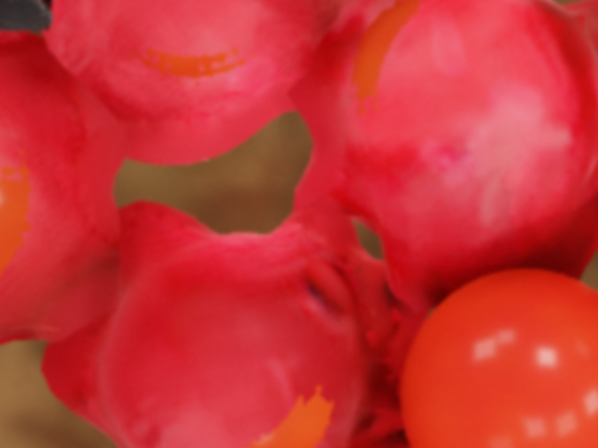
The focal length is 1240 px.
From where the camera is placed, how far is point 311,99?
1.049ft

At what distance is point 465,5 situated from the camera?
0.28m

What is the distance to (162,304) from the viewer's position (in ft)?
0.97

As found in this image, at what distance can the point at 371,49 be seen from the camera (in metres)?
0.29

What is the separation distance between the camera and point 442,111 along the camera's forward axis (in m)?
0.28

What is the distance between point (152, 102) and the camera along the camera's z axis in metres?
0.33

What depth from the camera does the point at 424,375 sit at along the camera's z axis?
291 mm
